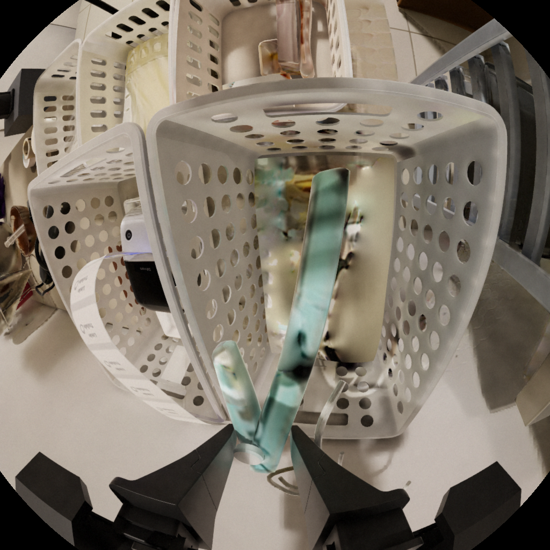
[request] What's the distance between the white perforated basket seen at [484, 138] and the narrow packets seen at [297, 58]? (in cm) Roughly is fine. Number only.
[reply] 14
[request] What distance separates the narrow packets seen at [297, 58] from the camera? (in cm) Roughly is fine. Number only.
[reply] 12
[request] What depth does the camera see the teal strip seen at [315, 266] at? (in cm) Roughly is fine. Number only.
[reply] 9
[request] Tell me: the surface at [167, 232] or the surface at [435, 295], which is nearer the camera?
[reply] surface at [167, 232]
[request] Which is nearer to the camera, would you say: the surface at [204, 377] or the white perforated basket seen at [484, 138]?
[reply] white perforated basket seen at [484, 138]
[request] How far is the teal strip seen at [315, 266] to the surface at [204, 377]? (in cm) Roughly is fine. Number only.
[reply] 15
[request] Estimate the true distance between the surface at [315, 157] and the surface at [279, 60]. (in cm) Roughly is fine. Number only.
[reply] 9
